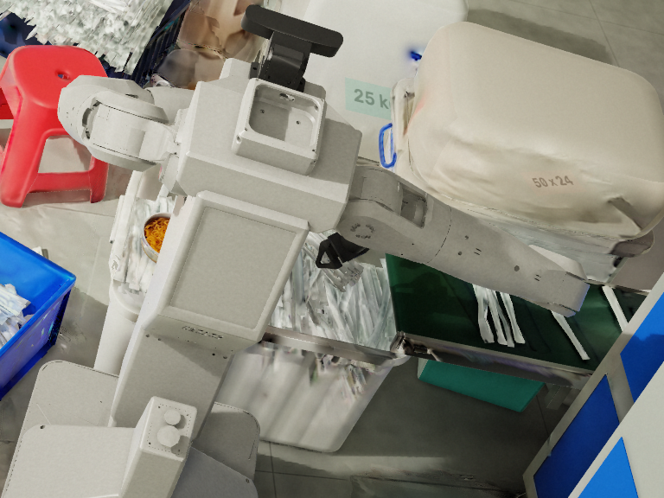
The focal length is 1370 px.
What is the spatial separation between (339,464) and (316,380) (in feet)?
1.02

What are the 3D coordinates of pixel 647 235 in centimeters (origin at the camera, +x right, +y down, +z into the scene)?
(86.4, -3.7, 376.5)

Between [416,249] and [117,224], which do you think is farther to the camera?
[117,224]

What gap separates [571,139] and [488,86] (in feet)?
0.84

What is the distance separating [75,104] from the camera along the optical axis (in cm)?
247.2

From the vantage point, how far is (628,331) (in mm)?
3043

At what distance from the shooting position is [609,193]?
353.3cm

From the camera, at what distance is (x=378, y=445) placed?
11.361ft

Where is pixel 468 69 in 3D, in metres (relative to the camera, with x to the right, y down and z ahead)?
(0.358, -0.472, 3.616)

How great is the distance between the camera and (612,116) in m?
3.68

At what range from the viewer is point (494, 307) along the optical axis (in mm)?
3233

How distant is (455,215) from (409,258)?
0.11m

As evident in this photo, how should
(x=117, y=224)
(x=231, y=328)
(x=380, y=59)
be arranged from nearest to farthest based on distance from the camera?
(x=231, y=328) < (x=117, y=224) < (x=380, y=59)

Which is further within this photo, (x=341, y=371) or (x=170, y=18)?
(x=170, y=18)

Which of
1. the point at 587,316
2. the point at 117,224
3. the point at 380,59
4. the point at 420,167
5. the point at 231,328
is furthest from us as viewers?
the point at 380,59

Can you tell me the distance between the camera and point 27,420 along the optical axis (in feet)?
9.51

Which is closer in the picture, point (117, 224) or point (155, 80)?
point (117, 224)

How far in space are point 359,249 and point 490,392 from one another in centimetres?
92.8

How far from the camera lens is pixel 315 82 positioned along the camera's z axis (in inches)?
158.94

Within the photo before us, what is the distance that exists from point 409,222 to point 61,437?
830mm

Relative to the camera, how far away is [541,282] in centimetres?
249.1

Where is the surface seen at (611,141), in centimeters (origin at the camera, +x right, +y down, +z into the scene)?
(73.0, -28.1, 358.6)

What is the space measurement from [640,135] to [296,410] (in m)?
1.20
